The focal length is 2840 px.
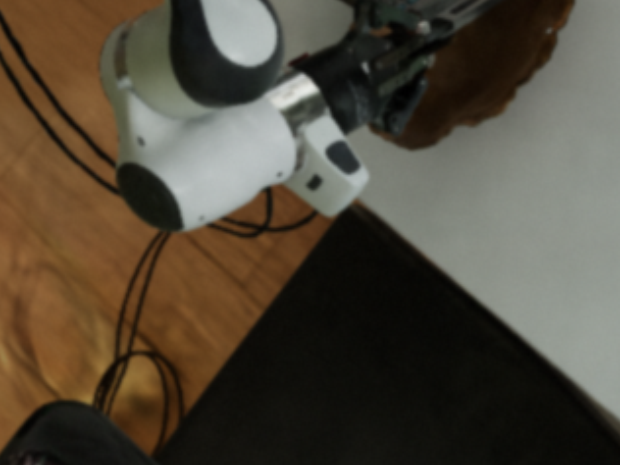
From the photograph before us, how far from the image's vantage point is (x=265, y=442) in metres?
2.87

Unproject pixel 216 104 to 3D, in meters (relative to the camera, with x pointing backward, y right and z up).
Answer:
(-2.257, -0.074, 0.101)

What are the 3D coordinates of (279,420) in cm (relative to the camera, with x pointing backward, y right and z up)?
(-287.0, -3.0, -18.9)

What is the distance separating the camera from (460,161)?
8.470ft

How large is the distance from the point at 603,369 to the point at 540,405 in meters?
0.28

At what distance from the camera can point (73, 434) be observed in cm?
275.7

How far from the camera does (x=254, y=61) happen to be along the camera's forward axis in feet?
7.33

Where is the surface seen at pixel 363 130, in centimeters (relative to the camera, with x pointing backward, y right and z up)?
(-265.5, 5.0, 9.5)

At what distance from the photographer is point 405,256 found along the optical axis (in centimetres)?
284.8

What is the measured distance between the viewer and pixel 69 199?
12.460 feet

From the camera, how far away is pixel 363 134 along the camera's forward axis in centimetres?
265.4

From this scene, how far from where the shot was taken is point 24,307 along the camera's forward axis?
12.395 feet

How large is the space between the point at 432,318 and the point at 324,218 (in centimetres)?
76.7

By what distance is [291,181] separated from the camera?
2395 mm
